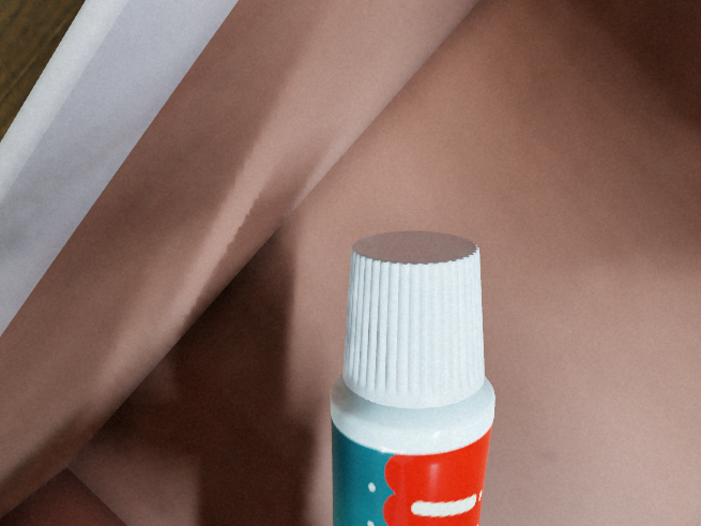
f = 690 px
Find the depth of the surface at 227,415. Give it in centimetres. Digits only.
15.9
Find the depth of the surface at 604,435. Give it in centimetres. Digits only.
13.2
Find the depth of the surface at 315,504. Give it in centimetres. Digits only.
15.9
